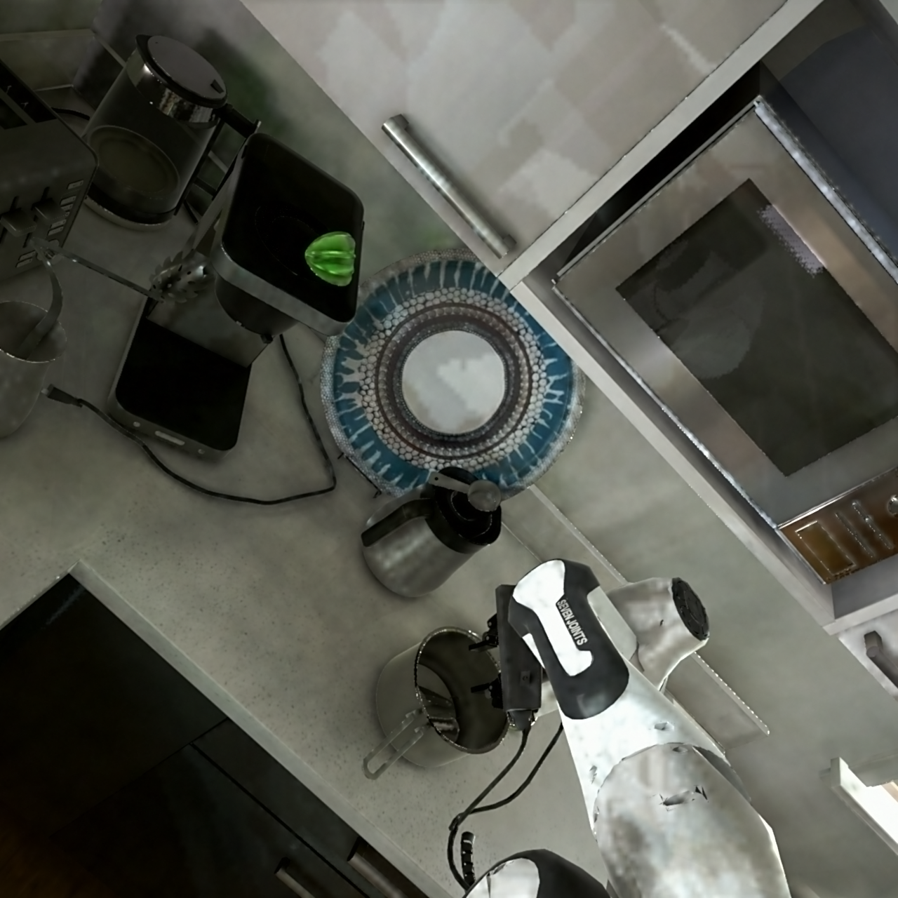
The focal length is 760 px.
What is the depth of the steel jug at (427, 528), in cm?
114.8
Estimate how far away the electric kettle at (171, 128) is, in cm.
114.0
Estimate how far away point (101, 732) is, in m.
1.12
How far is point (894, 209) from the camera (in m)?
1.00
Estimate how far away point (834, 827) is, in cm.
159.6
